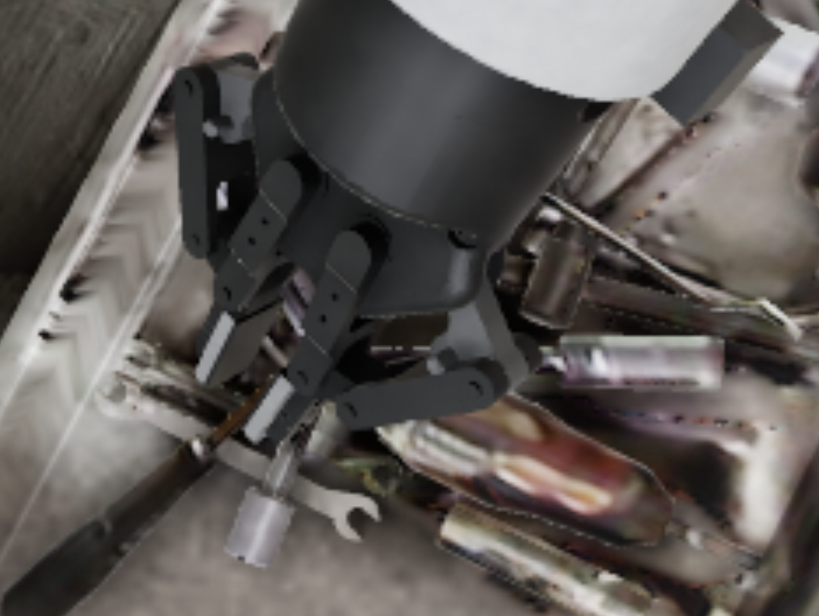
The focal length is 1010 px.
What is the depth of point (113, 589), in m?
0.378
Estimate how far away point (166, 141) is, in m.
0.376
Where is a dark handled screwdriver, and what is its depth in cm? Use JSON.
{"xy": [36, 603], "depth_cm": 35.9}
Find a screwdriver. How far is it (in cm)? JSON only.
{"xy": [568, 484], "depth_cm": 32.1}
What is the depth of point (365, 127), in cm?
21.7
